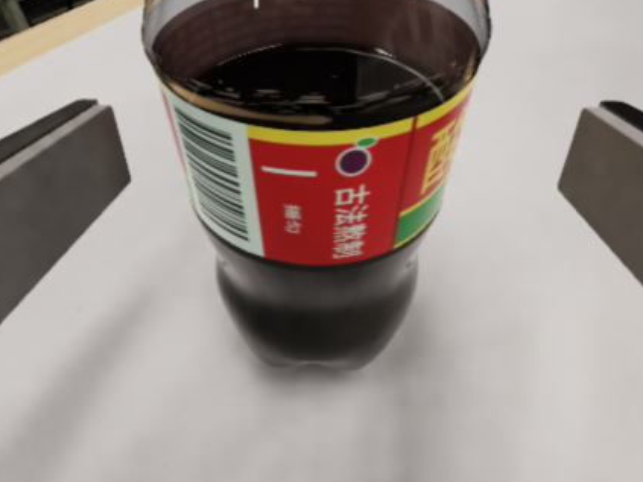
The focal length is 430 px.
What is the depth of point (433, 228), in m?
0.176
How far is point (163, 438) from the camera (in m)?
0.123
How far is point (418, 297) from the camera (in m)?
0.154
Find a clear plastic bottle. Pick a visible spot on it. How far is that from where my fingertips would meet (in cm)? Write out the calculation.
Where the fingertips would meet: pixel (337, 145), depth ~ 8.7 cm
Clear plastic bottle: pixel (377, 37), depth ~ 5.5 cm
Forward = object depth - fingertip depth = 5.5 - 8.7 = -3.2 cm
Right of the fingertips ~ 0.3 cm
Down from the fingertips ~ -0.9 cm
Total distance = sqrt(forward**2 + right**2 + down**2) = sqrt((-3.2)**2 + 0.3**2 + (-0.9)**2) = 3.3 cm
